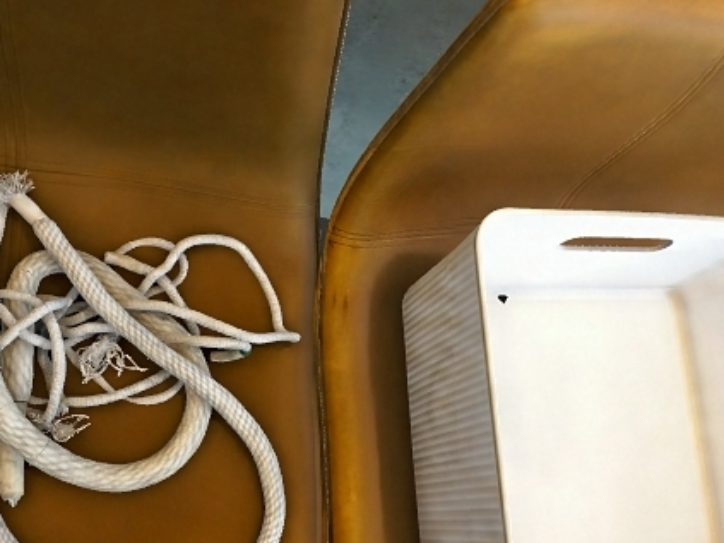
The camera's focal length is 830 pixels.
distance camera to the long white cord at (242, 348): 58 centimeters
range to the white storage box at (634, 423): 70 centimeters
point (565, 95) camera distance: 52 centimeters
depth of point (142, 9): 46 centimeters
point (540, 295) observed depth: 70 centimeters
point (646, 17) z distance from camera: 48 centimeters
point (623, 298) depth estimate: 72 centimeters
the white storage box at (634, 423) to the long white cord at (242, 348) straight line: 35 centimeters
